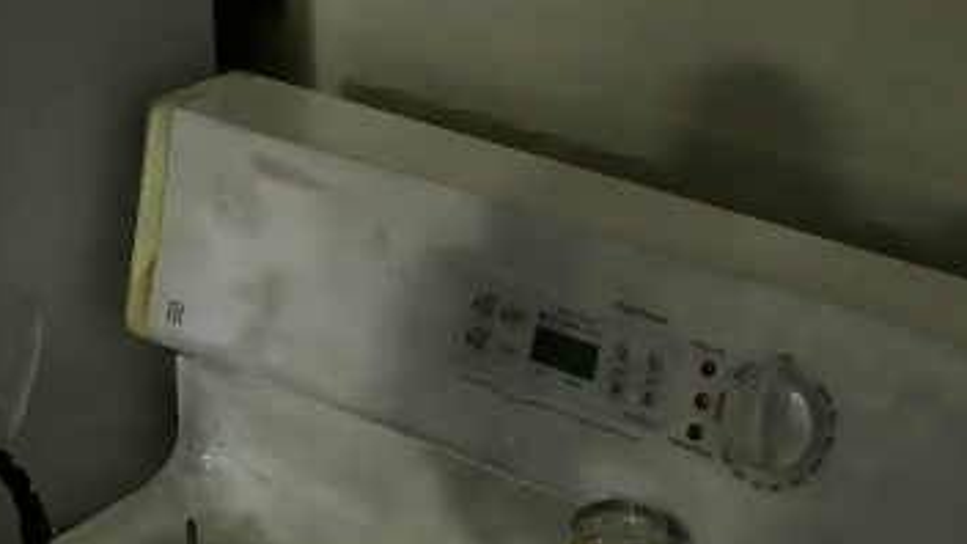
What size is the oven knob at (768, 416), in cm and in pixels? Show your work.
True size ≈ 5.3 cm
Opposite edges: (748, 376), (793, 466)
Apparent size = sqrt((793 - 748)^2 + (466 - 376)^2) = 101 px
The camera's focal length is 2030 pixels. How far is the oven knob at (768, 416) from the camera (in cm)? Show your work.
Depth = focal length * true size / apparent size = 2030 * 5.3 / 101 = 106.5 cm
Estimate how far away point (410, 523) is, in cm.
131.2
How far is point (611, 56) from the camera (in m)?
1.319
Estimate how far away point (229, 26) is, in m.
1.507
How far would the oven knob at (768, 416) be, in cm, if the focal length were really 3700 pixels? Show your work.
Depth = focal length * true size / apparent size = 3700 * 5.3 / 101 = 194.2 cm
